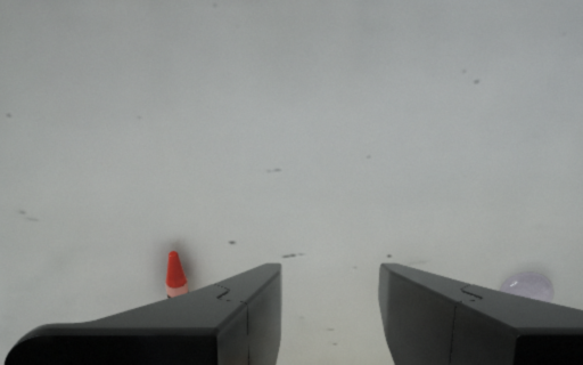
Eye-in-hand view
* **the crayon located at (174, 276) depth value:** 21.6 cm
* **point (154, 361) depth value:** 8.1 cm
* **point (256, 145) depth value:** 19.0 cm
* **point (118, 14) depth value:** 16.5 cm
